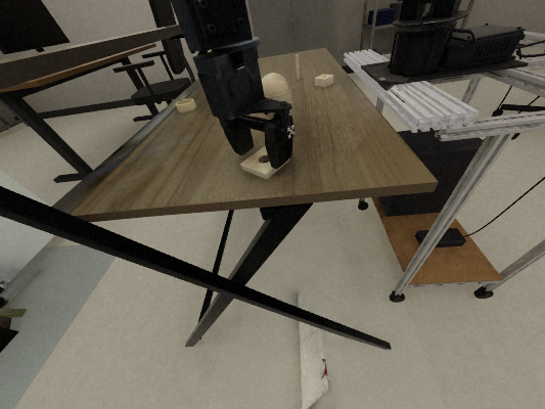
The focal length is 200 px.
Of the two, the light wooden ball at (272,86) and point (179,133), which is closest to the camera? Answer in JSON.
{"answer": "light wooden ball at (272,86)"}
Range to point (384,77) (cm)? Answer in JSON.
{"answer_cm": 38.1}
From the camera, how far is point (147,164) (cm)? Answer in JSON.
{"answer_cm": 30.8}
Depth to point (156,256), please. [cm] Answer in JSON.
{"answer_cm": 28.6}
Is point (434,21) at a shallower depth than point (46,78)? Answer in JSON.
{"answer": true}
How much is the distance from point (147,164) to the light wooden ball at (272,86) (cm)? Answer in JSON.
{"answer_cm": 21.0}
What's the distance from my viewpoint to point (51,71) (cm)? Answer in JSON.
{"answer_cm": 23.2}
